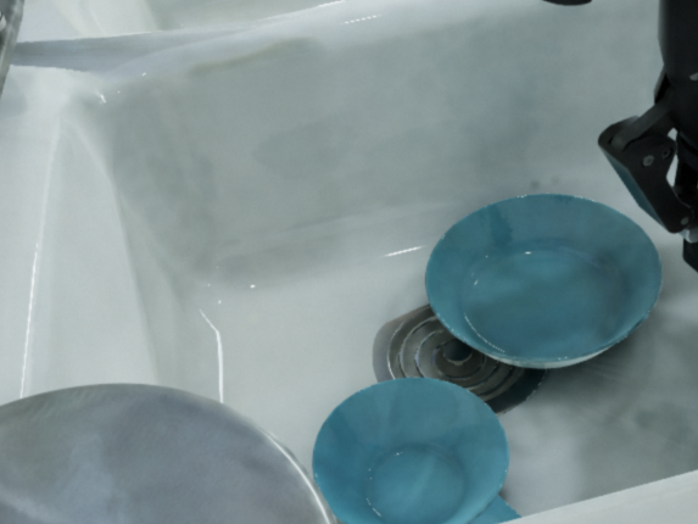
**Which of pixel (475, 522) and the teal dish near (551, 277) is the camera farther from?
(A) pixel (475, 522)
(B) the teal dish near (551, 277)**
(B) the teal dish near (551, 277)

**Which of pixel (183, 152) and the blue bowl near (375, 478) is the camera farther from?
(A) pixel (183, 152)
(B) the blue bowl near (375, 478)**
(A) pixel (183, 152)

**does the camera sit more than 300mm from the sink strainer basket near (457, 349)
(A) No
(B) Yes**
(B) Yes

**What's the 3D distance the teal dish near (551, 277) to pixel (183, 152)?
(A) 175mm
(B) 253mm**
(B) 253mm

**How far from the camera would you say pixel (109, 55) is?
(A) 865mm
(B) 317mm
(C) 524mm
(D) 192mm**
(C) 524mm

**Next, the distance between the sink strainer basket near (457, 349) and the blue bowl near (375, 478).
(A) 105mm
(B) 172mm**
(A) 105mm

